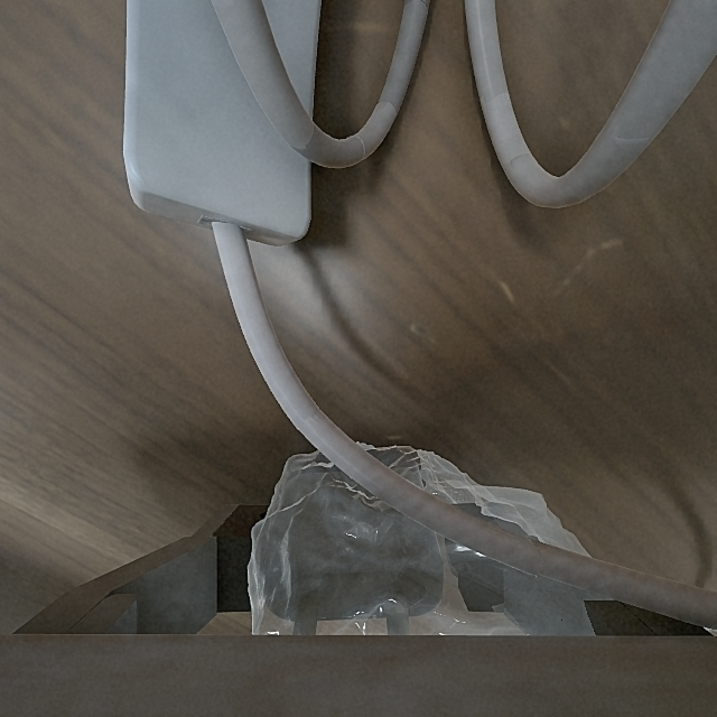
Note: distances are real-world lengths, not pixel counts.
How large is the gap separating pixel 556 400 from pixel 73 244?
0.14 m

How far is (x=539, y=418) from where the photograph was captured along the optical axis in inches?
3.25

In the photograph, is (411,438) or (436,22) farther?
(411,438)

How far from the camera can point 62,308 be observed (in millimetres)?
71

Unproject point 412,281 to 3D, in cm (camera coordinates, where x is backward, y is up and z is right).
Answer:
(-6.9, 2.0, 1.4)

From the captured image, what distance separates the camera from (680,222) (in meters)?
0.06

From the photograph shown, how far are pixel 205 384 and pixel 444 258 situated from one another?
2.99 inches

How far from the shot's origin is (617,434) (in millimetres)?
85

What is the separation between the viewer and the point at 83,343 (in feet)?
0.24

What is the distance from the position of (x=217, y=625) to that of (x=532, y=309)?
180 mm

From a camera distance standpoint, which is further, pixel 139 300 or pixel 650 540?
pixel 650 540

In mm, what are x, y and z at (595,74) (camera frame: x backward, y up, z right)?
(-55, 59, 49)

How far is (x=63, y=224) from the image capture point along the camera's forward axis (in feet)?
0.21

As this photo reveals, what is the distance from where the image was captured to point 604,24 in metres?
0.05

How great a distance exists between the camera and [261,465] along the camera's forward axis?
0.09 metres

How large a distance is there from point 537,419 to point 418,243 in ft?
0.21

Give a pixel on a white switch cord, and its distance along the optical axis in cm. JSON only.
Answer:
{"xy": [195, 89], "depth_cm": 3.4}
